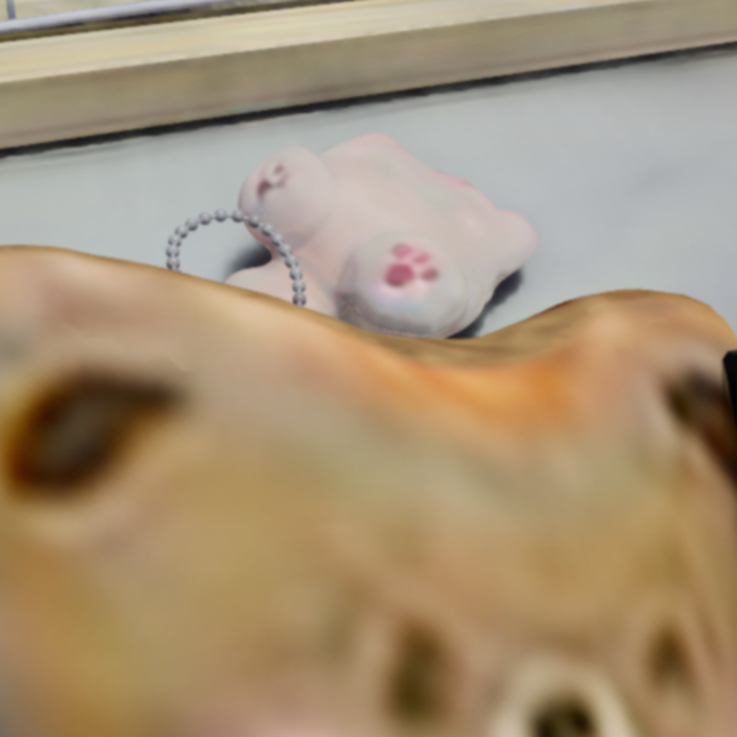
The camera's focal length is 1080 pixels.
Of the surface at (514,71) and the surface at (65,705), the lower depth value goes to the surface at (65,705).
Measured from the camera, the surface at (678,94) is 0.41 metres away.
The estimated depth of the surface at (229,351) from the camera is 0.07 metres.
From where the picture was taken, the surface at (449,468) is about 0.07 metres away.
